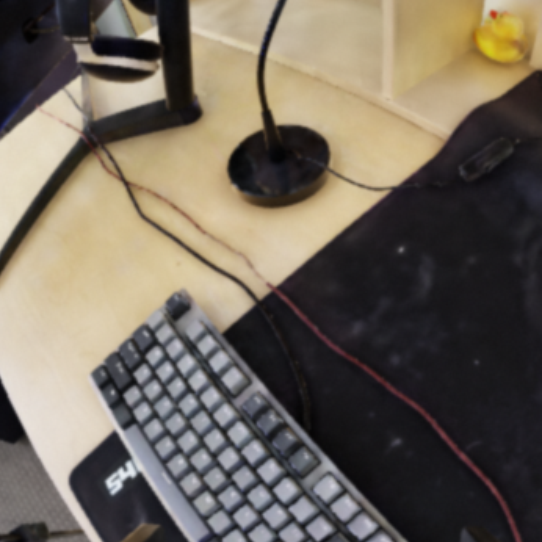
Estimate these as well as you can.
[request] i need the depth for pixel (102, 121)
[reply] 610 mm
[request] Distance, the yellow rubber duck at (498, 41) to pixel (74, 88)?
[reply] 757 mm
[request] I'd like the distance from the camera to the headphones at (115, 68).
[reply] 429 mm
[request] distance from pixel (287, 351) to the headphones at (115, 68)?
[reply] 362 mm
[request] Of pixel (409, 79) and pixel (436, 235), which lies nearer to the camera?
[reply] pixel (436, 235)
[request] How far apart, point to point, are the black gooseneck stand at (267, 162) and pixel (409, 79)?
[reply] 220 mm
[request] What is the distance between the camera and the yellow rubber duck at (498, 41)?
[reply] 492 mm
